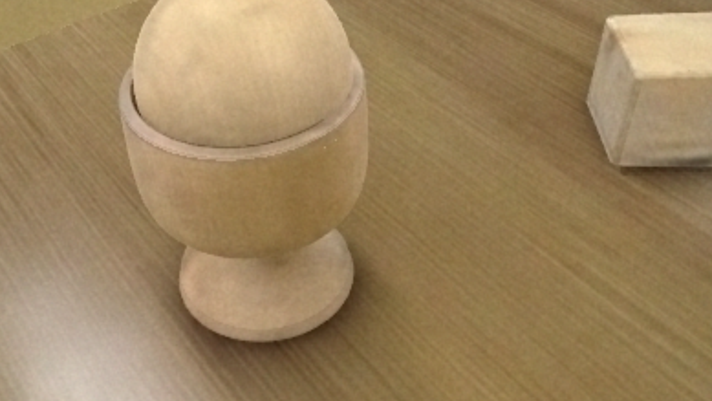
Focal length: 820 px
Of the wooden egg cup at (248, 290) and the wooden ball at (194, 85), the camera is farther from the wooden egg cup.
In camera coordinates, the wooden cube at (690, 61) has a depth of 20.8 cm.
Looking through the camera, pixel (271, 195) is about 14.6 cm away.
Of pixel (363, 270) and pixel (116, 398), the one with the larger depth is pixel (363, 270).
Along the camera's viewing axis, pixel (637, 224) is 20.8 cm out.
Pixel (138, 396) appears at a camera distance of 16.9 cm.
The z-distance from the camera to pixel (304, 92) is 14.1 cm.
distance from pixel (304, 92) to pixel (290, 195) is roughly 1.9 cm
